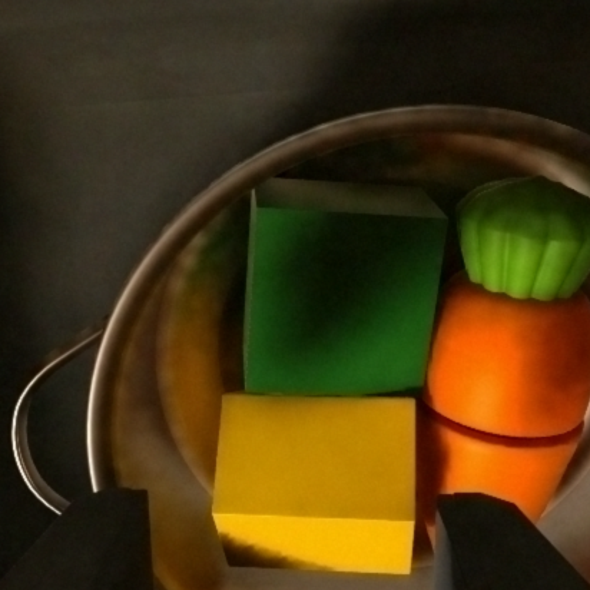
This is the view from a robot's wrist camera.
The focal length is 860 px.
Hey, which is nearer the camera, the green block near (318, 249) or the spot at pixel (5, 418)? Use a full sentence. Out of the green block near (318, 249) and the spot at pixel (5, 418), closest to the camera is the green block near (318, 249).
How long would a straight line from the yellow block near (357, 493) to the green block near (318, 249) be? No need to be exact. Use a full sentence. In the real scene, the yellow block near (357, 493) and the green block near (318, 249) are separated by 5 centimeters, point to point.
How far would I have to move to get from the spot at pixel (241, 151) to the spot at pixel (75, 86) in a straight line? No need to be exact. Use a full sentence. Measured point to point, the spot at pixel (241, 151) and the spot at pixel (75, 86) are 4 centimeters apart.
